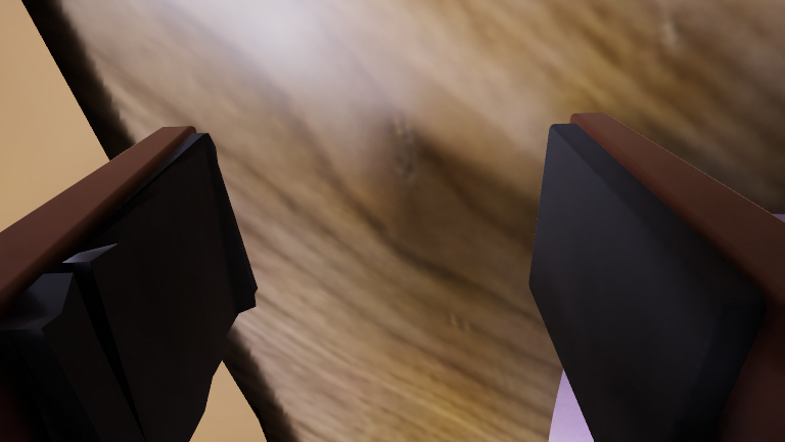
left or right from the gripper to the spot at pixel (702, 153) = Right
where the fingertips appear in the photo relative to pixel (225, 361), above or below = Above
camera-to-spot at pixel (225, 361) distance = 12.7 centimeters
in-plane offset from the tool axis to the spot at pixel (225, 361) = 4.3 centimeters to the left and 6.3 centimeters down
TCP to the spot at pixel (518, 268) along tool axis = 3.1 centimeters
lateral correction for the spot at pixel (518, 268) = 3.0 centimeters to the right
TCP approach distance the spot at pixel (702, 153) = 3.1 centimeters
